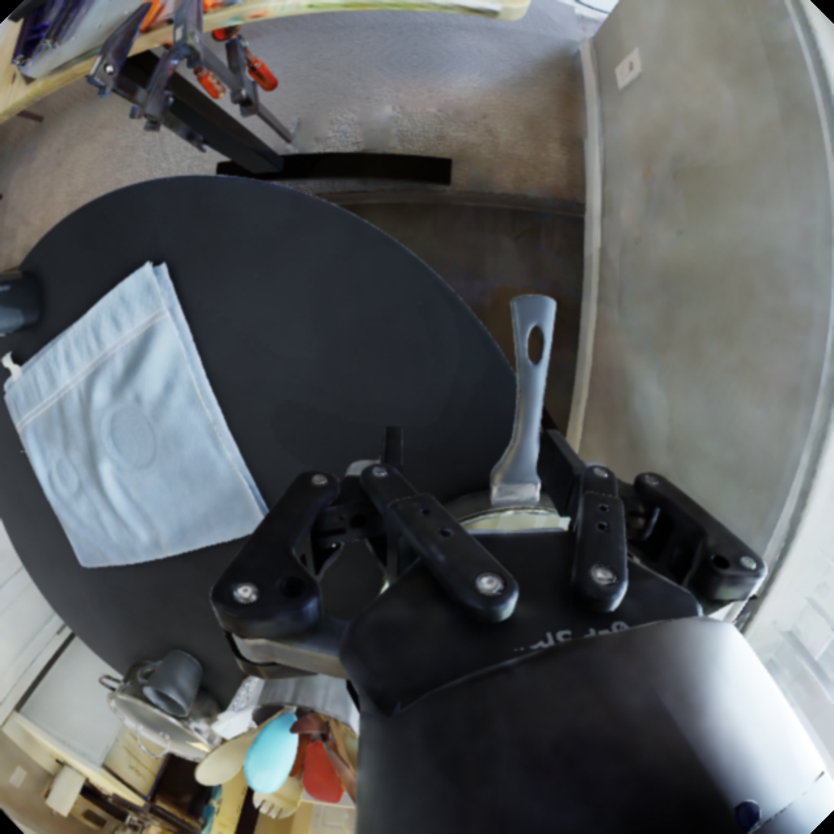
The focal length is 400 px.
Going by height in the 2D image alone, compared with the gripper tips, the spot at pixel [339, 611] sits lower.
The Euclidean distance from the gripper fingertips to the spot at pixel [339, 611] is 418 millimeters.
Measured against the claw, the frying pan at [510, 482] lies right.
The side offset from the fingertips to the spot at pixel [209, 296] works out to 232 millimeters to the left.
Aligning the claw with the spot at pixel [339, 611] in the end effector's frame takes 123 millimeters to the left and 348 millimeters down.
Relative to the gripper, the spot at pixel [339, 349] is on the left.
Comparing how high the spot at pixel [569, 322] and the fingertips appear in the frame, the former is higher.
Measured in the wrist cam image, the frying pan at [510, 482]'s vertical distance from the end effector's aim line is 110 millimeters down.
